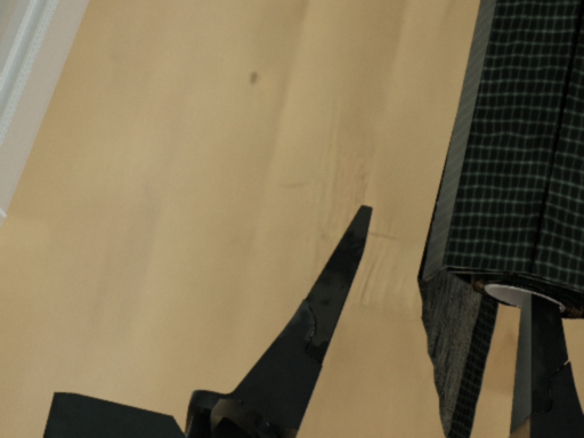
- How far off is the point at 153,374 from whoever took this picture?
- 1047 mm
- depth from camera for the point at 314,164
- 1065 mm
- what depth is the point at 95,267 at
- 1060 mm
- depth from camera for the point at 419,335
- 1044 mm
